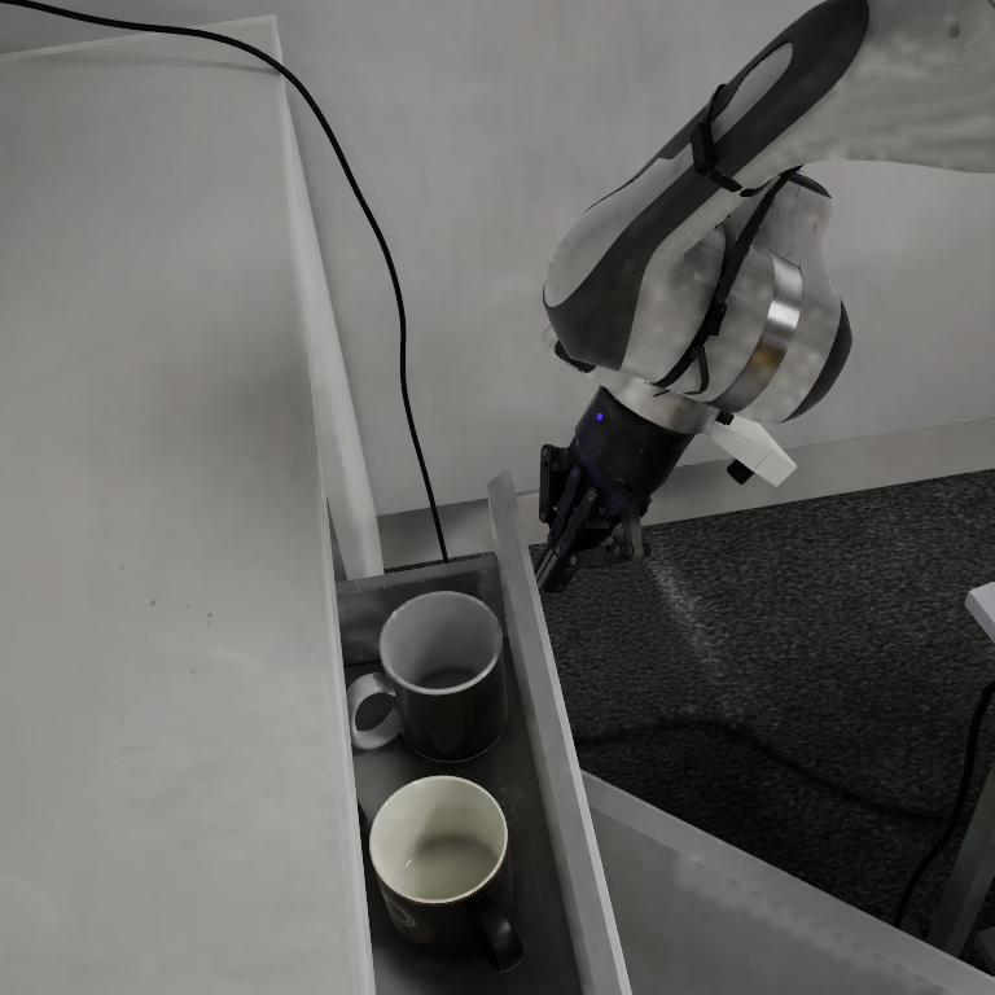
nearer of the black mug at (452, 899) and the mug at (437, 665):
The black mug
required jaw opening for the mug at (437, 665):
0.104 metres
the black mug at (452, 899) breadth:
0.087 metres
